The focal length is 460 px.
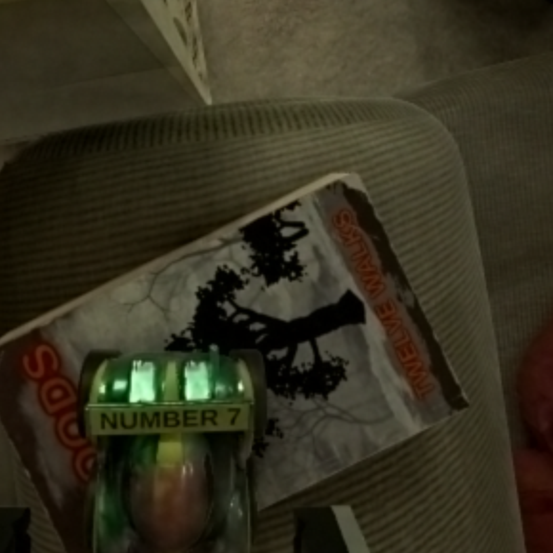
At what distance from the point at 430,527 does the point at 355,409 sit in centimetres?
10.7

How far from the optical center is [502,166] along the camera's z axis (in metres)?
0.489

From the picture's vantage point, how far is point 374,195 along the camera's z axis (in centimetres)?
24.2

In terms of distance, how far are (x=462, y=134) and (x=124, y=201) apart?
383 millimetres

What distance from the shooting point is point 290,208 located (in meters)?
0.185

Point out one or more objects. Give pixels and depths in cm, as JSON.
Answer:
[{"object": "small green car", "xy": [201, 504], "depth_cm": 15.6}]

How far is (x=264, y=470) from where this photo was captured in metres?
0.210

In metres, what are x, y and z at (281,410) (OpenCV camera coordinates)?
(-0.002, 0.048, 0.206)

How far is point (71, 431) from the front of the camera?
0.193 metres

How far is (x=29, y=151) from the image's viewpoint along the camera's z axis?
0.236 metres

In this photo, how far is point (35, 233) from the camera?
216 millimetres

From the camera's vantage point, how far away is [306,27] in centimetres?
78.8

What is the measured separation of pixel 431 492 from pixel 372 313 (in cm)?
12.4

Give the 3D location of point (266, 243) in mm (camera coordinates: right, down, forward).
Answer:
(-6, -16, 187)
